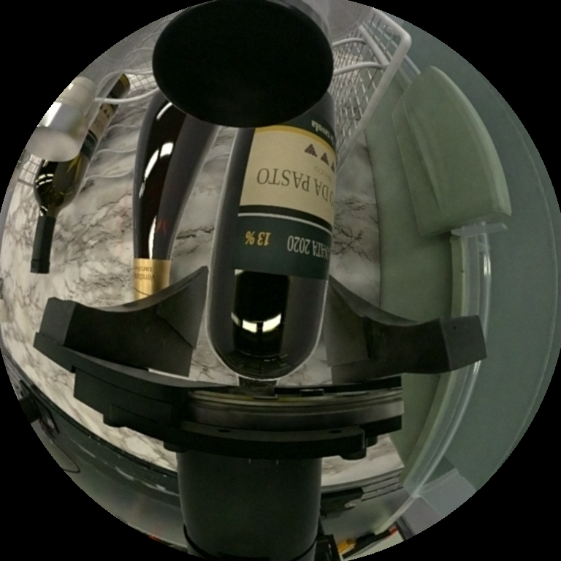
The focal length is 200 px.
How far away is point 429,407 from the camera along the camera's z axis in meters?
0.074

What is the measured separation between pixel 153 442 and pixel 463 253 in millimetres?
337

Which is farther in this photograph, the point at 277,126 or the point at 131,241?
the point at 131,241

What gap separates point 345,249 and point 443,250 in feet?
0.312

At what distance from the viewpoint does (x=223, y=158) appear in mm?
165

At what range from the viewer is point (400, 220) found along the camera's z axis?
0.125m

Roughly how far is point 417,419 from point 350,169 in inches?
8.64

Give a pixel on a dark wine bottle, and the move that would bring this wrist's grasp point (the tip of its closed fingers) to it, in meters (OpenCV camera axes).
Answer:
[283, 198], offset (0.014, -0.027, -0.052)

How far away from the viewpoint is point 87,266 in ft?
0.509

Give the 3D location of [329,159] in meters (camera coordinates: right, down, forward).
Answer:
(0.029, -0.072, 0.101)

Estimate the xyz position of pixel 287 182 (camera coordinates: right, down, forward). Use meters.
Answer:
(0.003, -0.048, 0.089)

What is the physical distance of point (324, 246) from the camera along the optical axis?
103 millimetres

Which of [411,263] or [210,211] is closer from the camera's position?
[411,263]

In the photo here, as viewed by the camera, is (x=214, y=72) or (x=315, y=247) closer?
(x=214, y=72)

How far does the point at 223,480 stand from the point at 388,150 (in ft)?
0.710

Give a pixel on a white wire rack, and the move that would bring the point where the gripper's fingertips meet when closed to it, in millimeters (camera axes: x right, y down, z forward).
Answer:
(337,71), offset (41, -91, -85)

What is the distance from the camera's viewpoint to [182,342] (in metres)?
0.106

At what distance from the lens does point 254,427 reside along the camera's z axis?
0.030m

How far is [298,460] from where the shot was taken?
0.040 meters
